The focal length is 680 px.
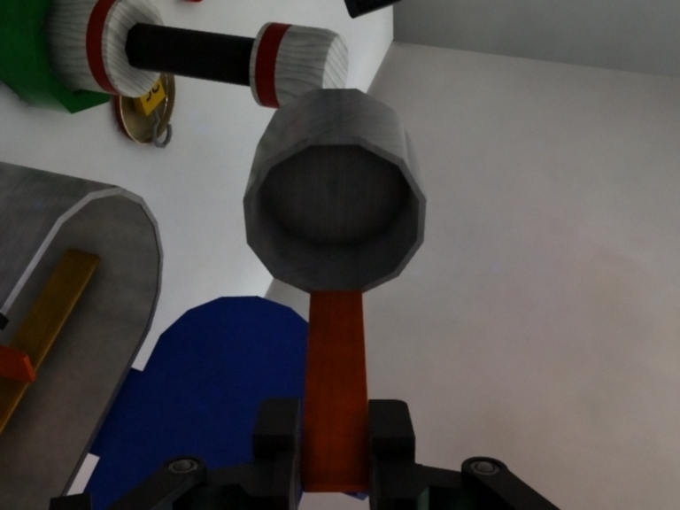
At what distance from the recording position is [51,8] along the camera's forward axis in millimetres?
337

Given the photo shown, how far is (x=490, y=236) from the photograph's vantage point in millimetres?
814

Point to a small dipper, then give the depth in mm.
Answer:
(300, 203), 196 mm

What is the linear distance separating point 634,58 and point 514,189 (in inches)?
12.02

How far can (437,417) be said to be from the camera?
0.671 meters

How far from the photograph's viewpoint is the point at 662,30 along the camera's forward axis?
36.71 inches

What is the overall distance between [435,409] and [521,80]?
551mm

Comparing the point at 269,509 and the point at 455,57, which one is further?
the point at 455,57

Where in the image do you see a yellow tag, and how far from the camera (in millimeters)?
[155, 93], 466 millimeters

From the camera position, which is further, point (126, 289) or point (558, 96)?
point (558, 96)

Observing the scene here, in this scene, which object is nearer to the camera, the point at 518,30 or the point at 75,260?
the point at 75,260

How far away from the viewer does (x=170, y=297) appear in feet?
1.858

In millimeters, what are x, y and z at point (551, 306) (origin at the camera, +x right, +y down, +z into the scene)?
(231, 57, 744)

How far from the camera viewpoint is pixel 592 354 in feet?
2.305

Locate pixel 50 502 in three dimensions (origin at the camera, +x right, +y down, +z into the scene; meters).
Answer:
(-0.044, 0.038, 0.105)

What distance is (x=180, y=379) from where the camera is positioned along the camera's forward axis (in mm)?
306

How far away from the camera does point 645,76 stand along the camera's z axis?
0.984m

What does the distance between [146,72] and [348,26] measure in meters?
0.541

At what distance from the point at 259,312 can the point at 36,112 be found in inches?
6.97
